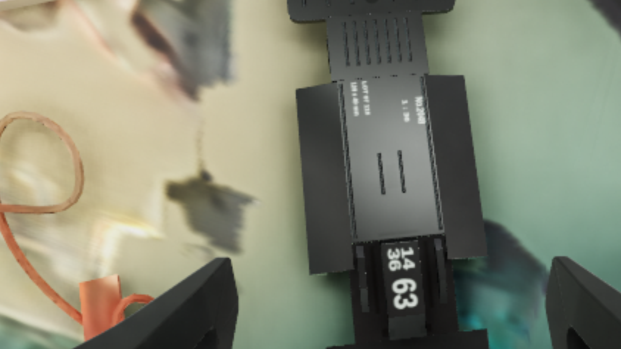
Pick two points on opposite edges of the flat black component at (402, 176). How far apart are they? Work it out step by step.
Actual size ≈ 4.9 cm
Edge pixels: (303, 189), (476, 168)
Apparent size = √((476 − 303)² + (189 − 168)²) = 174 px
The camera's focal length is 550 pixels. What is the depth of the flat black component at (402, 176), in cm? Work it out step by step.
Distance = focal length × actual size ÷ apparent size = 550 × 4.9 ÷ 174 = 15.5 cm
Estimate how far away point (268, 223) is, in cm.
16.2
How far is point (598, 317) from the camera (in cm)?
9.1
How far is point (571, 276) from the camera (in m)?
0.103
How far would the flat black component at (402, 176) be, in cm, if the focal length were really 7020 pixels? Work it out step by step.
Distance = focal length × actual size ÷ apparent size = 7020 × 4.9 ÷ 174 = 197.7 cm
